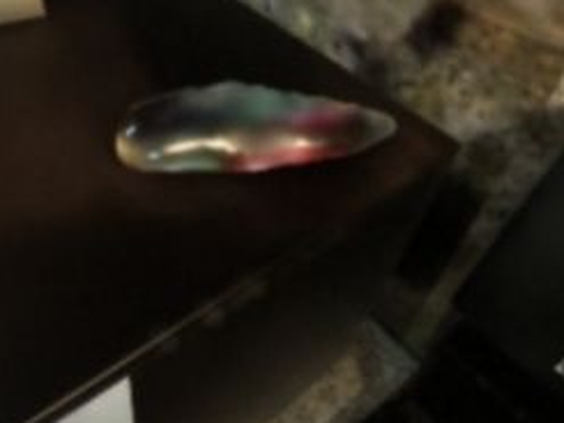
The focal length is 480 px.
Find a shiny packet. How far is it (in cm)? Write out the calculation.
Pixel: (254, 132)
Opposite edges: (120, 128), (393, 121)
Size in the image = sqrt((393 - 120)**2 + (128 - 121)**2) = 273 px
Real size ~ 15.4 cm
Distance = focal length * real size / size in the image = 480 * 15.4 / 273 = 27.1 cm
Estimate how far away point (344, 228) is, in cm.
25.0
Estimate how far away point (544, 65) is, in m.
0.316
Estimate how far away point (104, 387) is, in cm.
17.7
